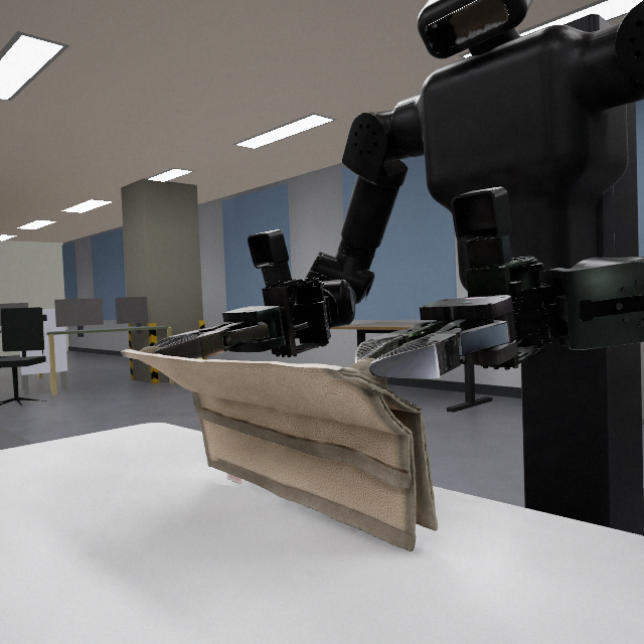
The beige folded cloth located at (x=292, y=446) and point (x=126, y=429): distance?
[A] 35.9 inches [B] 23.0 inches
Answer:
B
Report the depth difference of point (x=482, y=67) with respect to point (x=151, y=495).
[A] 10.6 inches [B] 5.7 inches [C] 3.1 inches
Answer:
B
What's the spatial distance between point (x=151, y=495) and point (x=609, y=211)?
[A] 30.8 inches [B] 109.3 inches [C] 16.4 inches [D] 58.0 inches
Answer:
A
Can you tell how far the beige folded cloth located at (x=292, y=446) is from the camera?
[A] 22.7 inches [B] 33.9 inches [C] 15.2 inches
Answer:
A
